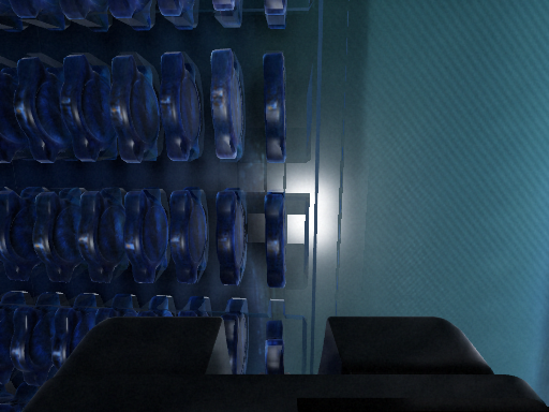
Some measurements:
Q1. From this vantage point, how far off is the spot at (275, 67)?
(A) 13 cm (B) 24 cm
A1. A

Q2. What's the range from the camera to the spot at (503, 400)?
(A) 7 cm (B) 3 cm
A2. B

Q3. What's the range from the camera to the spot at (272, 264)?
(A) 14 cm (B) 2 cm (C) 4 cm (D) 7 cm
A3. A

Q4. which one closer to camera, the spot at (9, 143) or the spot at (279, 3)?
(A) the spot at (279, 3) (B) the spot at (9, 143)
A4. A

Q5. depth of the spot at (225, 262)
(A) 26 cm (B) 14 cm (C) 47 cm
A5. B

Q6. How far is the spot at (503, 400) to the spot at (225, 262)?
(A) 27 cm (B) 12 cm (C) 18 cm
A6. B

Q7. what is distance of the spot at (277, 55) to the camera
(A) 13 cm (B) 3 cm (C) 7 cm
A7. A

